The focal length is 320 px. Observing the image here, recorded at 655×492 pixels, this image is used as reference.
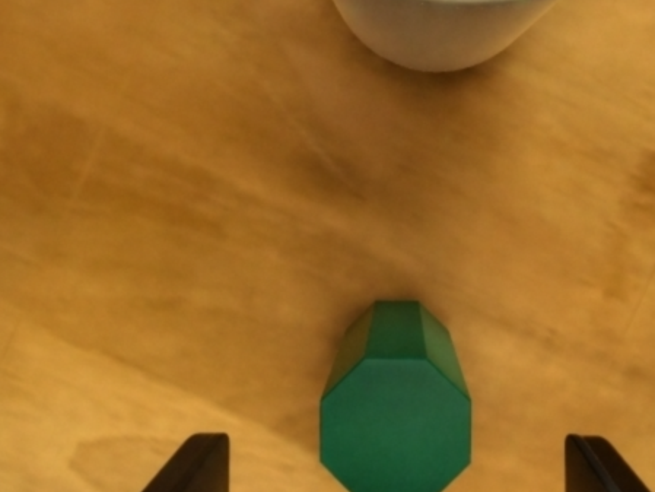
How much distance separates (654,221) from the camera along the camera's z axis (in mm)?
92

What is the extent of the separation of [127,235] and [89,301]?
28mm

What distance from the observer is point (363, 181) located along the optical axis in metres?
0.11

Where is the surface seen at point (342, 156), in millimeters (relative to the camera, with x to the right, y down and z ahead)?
(7, -34, 113)

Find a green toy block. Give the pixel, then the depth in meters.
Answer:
(410,367), 0.083 meters

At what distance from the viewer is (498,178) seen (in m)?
0.10

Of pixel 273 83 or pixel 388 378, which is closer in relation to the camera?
pixel 388 378

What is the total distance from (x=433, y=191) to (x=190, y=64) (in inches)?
3.87

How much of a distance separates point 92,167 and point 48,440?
101mm

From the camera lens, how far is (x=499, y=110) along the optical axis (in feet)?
0.32

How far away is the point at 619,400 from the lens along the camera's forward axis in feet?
0.36

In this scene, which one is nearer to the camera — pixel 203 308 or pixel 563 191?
pixel 563 191

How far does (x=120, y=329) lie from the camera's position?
0.480ft

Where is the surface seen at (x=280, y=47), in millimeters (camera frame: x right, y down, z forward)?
(-15, -72, 110)

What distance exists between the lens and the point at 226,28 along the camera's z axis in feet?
0.37

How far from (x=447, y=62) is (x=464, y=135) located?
0.03 m

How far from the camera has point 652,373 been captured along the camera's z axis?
10.4cm

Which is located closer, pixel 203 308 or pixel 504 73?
pixel 504 73
